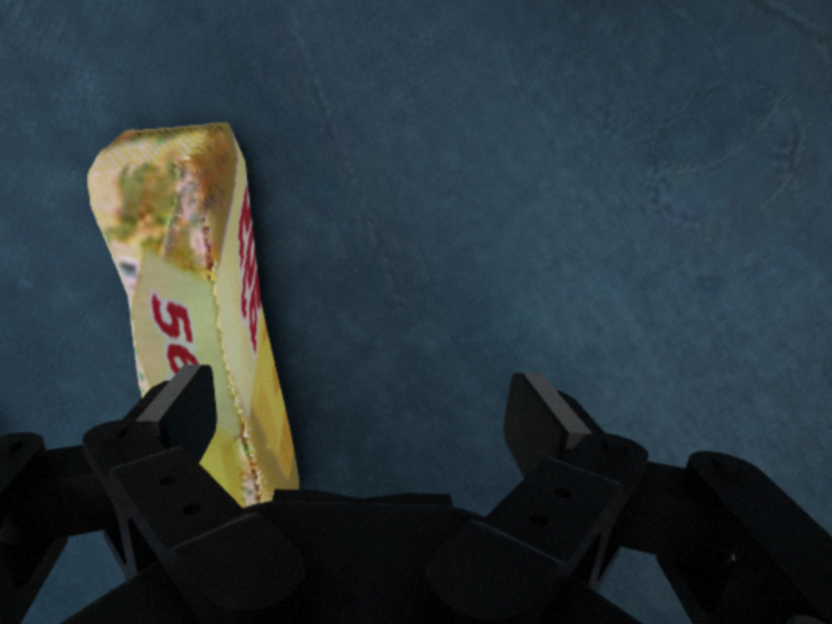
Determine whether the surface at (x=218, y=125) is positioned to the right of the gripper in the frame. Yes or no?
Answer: no
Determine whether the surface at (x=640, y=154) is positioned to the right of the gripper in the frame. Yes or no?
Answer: yes
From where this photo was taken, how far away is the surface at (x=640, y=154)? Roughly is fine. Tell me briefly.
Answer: 9 in.
